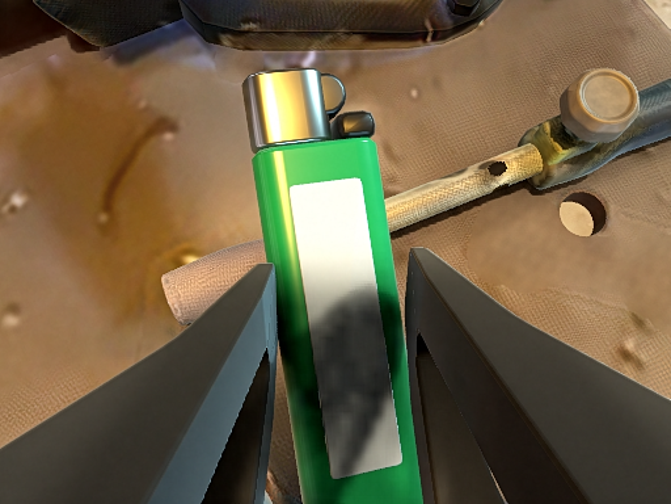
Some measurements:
[INFO] the gas torch at [548, 156] camera distance (inches): 9.6
[INFO] point-to-point distance the gas torch at [548, 156]–pixel [334, 53] (inches): 4.6
[INFO] distance camera to pixel [316, 339] (inches): 3.9
[INFO] estimated depth of pixel [420, 377] (inches): 3.5
[INFO] farther object (pixel [355, 431] | pixel [334, 53]): pixel [334, 53]
[INFO] Distance (pixel [260, 268], pixel [506, 225]) (inches): 7.8
